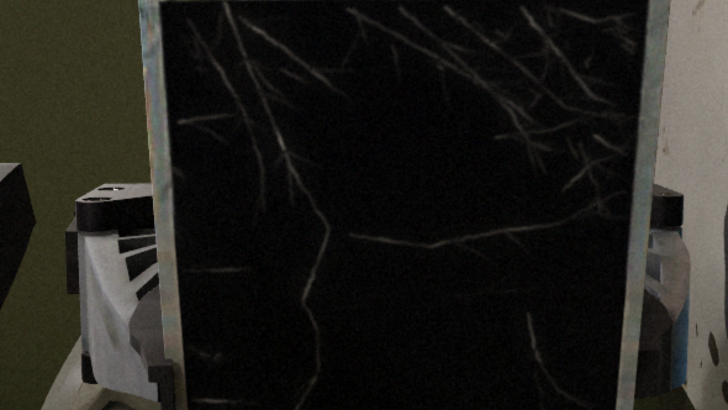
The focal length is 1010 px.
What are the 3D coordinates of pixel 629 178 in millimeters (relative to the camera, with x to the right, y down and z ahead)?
(37, -4, 142)

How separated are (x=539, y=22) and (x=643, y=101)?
19mm

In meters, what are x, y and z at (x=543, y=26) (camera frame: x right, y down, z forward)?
(0.024, -0.024, 0.134)

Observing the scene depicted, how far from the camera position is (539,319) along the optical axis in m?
0.149

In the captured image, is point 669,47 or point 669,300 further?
point 669,47

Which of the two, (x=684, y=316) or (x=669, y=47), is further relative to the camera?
(x=669, y=47)

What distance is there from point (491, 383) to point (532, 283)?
1.7 centimetres

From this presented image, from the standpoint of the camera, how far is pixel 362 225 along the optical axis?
14.3cm

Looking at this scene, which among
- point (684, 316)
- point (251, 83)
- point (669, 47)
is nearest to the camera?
point (251, 83)

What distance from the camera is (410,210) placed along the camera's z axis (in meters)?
0.142

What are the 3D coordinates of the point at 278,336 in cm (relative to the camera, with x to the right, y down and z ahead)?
(-1.3, 1.9, 14.9)

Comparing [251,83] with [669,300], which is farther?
[669,300]

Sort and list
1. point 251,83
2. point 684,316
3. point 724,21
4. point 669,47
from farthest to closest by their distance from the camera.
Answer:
point 669,47 → point 724,21 → point 684,316 → point 251,83

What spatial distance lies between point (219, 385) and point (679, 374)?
0.252 ft

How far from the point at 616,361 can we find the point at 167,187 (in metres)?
0.071

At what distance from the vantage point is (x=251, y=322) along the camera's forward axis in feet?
0.484

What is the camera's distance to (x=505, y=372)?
15.2cm

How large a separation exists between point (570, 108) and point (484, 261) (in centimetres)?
2.5

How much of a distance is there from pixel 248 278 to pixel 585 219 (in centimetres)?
4.9

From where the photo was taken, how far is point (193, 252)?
143mm

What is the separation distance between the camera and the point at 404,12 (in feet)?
0.435

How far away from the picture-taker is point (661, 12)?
0.134 metres

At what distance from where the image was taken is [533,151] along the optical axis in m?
0.140
